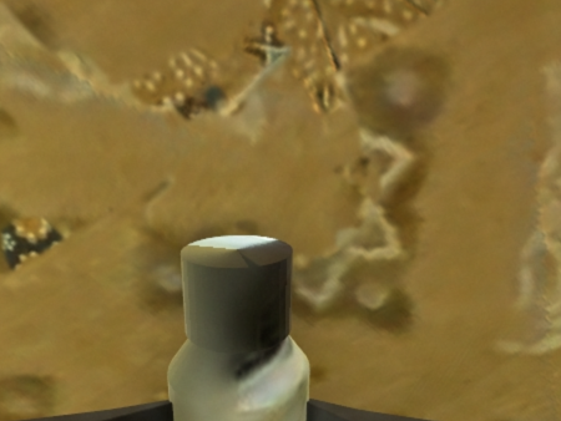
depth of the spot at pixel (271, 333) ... 8.3 cm
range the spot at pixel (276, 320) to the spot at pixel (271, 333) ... 0.3 cm
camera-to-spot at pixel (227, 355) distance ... 8.3 cm
